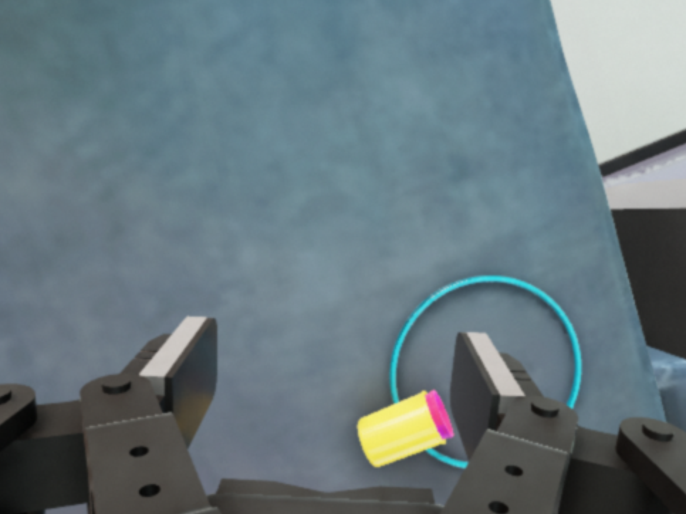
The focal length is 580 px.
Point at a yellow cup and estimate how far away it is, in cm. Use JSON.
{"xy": [412, 429], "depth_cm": 38.3}
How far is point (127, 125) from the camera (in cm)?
38.2
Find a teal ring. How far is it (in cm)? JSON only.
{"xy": [490, 279], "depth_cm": 41.9}
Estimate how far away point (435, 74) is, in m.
0.407
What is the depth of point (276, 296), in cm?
40.5
